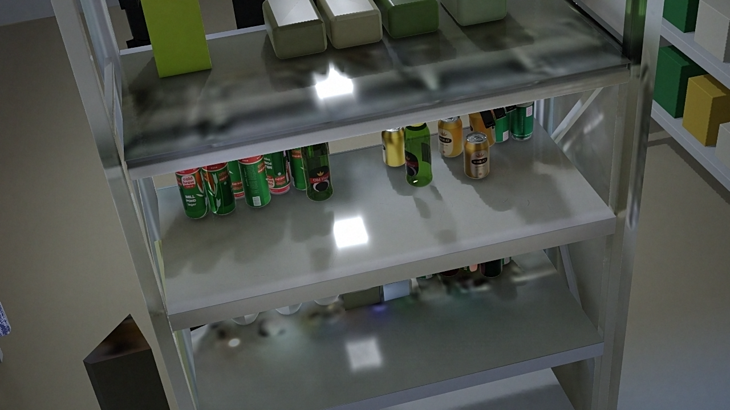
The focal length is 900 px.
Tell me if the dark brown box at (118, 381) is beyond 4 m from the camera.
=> no
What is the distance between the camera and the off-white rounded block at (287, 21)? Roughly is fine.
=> 2.1 m
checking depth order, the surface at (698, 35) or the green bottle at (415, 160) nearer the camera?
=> the green bottle at (415, 160)
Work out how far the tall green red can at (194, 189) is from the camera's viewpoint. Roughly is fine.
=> 2.3 m
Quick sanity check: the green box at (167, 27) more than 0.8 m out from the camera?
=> yes
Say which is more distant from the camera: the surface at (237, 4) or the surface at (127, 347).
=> the surface at (237, 4)
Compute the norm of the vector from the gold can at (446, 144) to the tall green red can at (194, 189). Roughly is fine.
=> 0.7 m
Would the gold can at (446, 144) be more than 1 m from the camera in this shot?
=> yes
